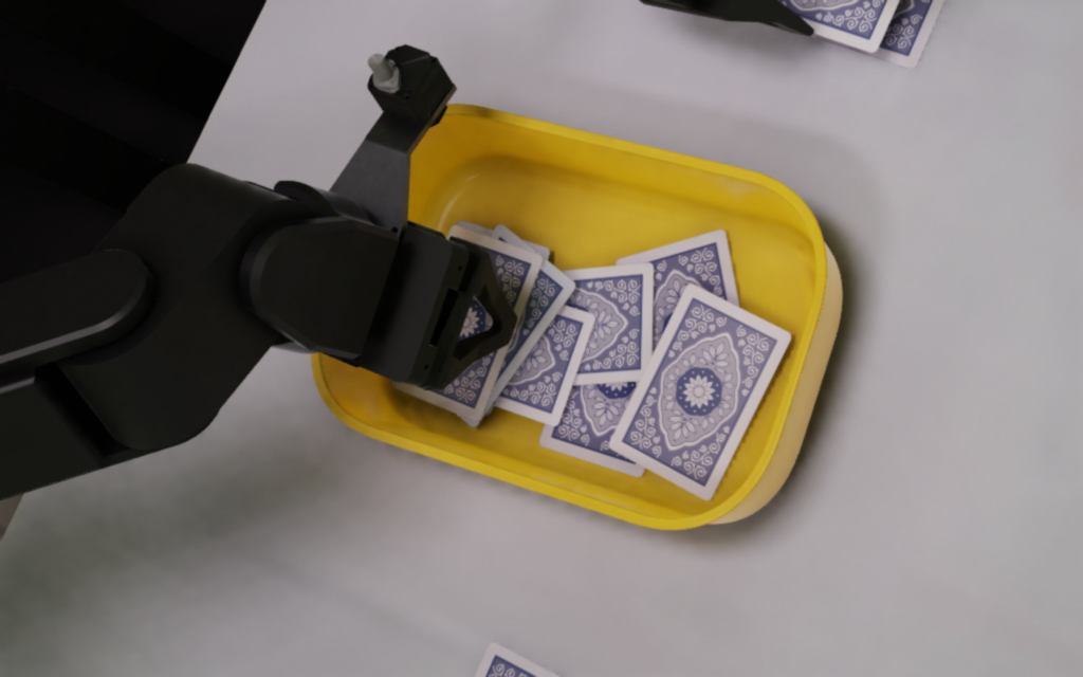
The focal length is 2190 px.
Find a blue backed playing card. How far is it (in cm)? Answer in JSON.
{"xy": [624, 351], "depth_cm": 103.7}
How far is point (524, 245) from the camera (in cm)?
106.7
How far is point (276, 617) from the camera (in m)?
1.099
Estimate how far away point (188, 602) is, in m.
1.122
